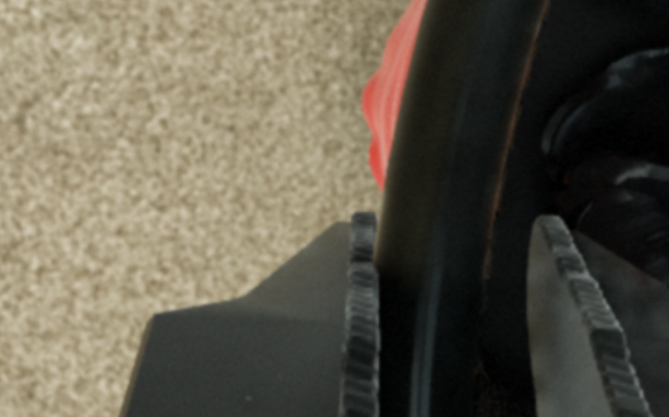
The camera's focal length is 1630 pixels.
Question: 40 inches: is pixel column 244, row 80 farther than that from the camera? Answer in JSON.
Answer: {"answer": false}

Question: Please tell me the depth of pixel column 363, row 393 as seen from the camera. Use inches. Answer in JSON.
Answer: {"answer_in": 3.5}

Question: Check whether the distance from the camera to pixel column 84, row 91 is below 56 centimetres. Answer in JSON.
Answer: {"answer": true}

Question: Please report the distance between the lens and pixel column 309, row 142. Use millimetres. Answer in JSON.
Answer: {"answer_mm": 401}

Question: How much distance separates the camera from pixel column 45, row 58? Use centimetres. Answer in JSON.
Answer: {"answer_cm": 39.4}

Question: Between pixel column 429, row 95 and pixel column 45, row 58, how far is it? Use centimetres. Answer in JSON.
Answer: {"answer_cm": 29.8}

